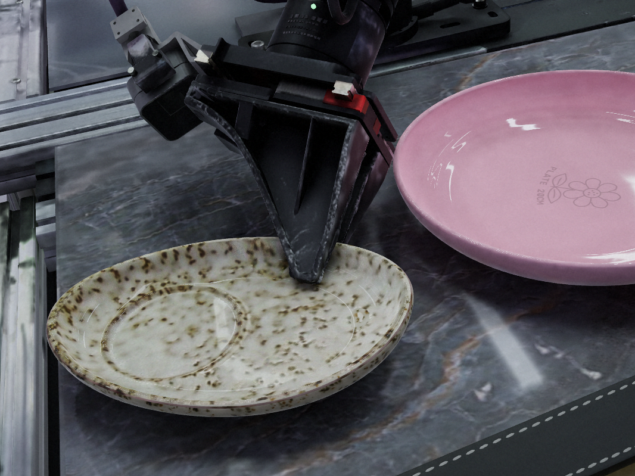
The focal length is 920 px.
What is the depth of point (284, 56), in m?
0.465
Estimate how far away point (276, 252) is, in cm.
46.7
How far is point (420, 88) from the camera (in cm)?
64.1
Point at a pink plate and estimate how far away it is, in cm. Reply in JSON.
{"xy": [554, 143], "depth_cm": 55.0}
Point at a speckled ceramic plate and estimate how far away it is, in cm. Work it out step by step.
Location: (248, 333)
Opposite edges: (46, 327), (406, 327)
Span in pixels = 406 - 46 = 360 px
Actual span ~ 16.9 cm
Distance from the camera = focal length * actual span / span in pixels = 920 * 16.9 / 360 = 43.2 cm
